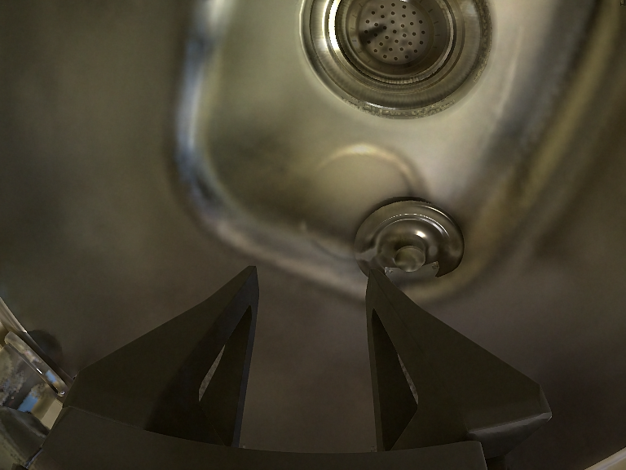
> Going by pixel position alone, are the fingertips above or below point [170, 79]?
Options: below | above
below
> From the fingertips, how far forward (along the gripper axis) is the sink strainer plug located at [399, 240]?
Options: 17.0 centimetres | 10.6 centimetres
10.6 centimetres
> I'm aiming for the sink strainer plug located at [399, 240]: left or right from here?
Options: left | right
right
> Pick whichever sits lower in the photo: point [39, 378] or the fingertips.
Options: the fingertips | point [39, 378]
point [39, 378]
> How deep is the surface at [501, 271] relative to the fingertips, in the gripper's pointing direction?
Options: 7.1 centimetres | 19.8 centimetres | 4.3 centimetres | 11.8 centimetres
7.1 centimetres
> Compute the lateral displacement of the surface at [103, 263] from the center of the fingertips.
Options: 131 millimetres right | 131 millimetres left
131 millimetres left
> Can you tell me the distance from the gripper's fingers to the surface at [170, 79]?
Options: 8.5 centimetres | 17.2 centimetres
17.2 centimetres
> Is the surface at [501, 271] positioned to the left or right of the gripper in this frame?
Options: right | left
right
